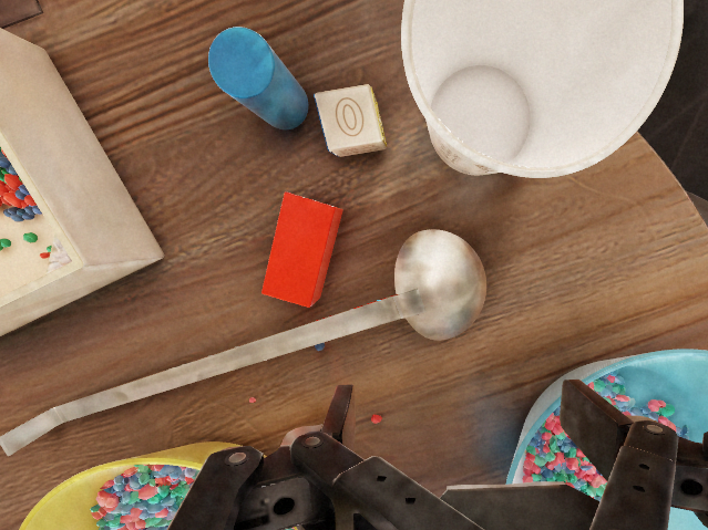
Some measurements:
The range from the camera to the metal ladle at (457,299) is 191 mm.
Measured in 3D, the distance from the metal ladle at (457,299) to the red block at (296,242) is 95 mm.
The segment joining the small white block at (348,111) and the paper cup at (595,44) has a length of 118 mm.
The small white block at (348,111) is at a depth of 212 mm.
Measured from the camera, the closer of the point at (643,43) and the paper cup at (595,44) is the point at (643,43).
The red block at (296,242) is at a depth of 224 mm.
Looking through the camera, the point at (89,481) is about 229 mm away.
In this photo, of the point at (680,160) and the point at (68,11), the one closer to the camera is the point at (68,11).
